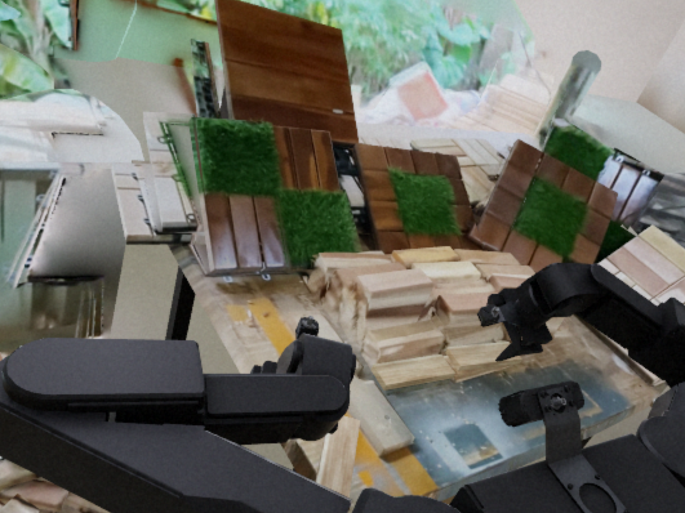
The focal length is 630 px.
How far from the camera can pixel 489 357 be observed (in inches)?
44.29

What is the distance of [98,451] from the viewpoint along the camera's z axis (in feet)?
1.718

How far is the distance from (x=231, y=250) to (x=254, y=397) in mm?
549

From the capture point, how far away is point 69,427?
1.761 feet

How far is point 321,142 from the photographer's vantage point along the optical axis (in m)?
1.322

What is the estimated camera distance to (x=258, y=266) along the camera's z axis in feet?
3.821

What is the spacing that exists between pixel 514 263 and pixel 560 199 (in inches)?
10.64

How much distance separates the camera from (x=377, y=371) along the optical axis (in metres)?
1.030

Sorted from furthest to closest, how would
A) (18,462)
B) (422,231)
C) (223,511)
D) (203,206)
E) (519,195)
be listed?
(519,195) → (422,231) → (203,206) → (18,462) → (223,511)

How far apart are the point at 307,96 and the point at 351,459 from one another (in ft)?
2.617

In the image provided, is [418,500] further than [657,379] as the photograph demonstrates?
No

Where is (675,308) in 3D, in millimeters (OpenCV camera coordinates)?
(533, 83, 976)

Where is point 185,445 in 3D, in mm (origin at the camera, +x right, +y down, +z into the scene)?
(-137, 165, 551)

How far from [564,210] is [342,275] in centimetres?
68.2

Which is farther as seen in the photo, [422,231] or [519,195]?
[519,195]

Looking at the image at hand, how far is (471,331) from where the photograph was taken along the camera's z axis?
119.0cm

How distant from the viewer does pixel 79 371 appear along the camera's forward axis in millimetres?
566
